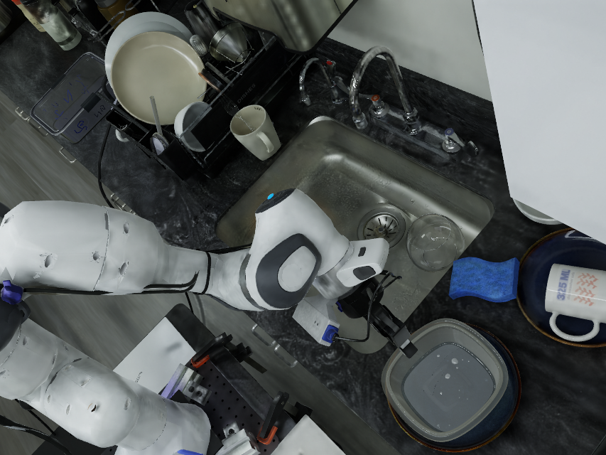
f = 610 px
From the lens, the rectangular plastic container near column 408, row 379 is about 105 centimeters away.
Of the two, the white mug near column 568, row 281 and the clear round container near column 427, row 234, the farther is the clear round container.
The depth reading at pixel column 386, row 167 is 146 centimeters.
